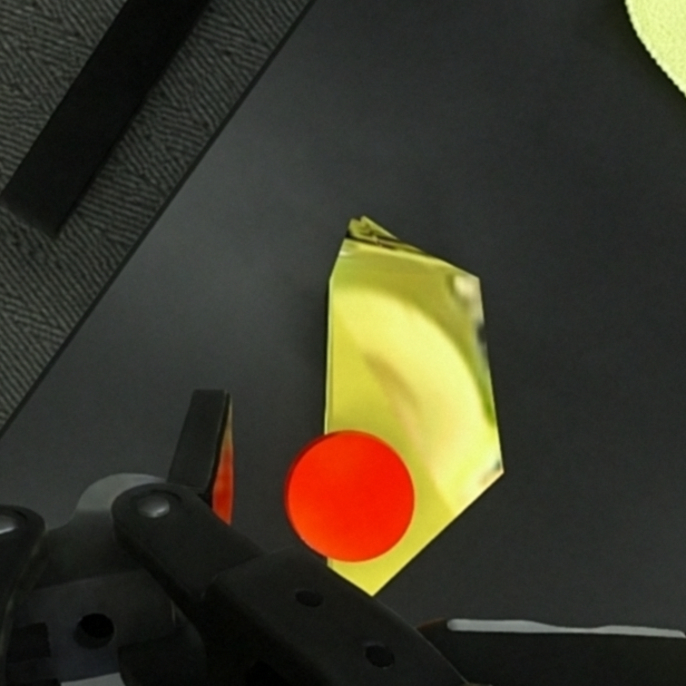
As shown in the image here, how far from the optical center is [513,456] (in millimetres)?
308

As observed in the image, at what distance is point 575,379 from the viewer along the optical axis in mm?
311

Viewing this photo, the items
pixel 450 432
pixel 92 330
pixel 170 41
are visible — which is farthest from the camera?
pixel 170 41

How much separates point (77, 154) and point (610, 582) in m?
0.798

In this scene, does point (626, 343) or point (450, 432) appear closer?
point (450, 432)

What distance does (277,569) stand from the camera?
9.2cm

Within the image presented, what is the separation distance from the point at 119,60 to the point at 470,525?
80.3cm

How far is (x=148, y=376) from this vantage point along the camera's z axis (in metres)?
0.300

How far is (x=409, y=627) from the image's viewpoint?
0.280ft

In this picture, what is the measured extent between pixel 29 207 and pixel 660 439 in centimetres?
79.4

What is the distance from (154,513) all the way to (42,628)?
0.024m

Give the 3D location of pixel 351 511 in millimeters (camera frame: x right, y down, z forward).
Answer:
(2, 41, 224)

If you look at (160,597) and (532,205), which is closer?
(160,597)

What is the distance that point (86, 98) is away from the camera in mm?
960

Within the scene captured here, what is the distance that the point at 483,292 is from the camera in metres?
0.310

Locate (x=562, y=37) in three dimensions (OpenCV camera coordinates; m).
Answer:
(0.073, -0.103, 0.316)

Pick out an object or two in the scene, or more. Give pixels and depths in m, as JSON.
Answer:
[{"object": "emergency stop box", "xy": [423, 361], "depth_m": 0.246}]

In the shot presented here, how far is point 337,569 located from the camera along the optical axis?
241mm
